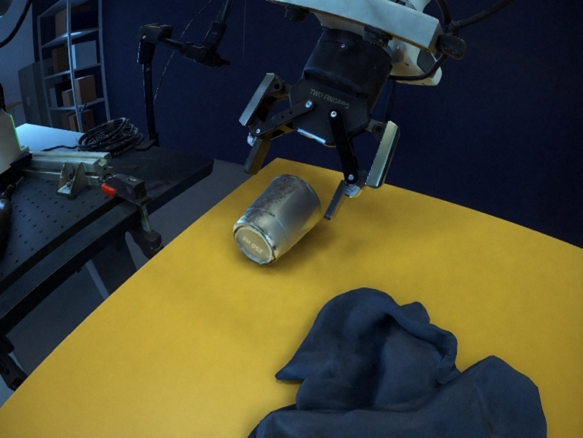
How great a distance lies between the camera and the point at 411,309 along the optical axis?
202 millimetres

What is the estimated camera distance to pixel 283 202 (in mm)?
252

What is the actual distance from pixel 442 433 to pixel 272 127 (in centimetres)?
28.1

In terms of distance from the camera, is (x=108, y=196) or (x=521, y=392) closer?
(x=521, y=392)

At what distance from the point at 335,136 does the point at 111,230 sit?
281 mm

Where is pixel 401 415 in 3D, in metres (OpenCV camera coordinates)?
(0.065, 0.117, 0.133)

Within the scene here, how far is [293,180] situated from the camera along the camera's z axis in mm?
271

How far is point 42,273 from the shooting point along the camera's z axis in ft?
0.737

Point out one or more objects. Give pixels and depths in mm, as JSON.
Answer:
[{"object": "metal cup", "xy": [277, 234], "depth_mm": 240}]

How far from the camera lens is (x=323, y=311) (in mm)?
206

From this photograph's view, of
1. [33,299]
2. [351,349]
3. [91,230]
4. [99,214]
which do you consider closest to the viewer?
[351,349]

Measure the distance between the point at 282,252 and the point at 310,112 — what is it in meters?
0.129

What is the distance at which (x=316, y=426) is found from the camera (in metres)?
0.129

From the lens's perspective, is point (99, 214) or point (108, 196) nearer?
point (99, 214)

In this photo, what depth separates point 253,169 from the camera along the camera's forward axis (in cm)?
28.6

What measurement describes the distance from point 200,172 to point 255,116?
0.672ft

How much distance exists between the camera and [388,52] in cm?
21.8

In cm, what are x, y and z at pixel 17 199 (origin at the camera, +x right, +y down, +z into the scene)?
(-45.9, -3.2, 31.7)
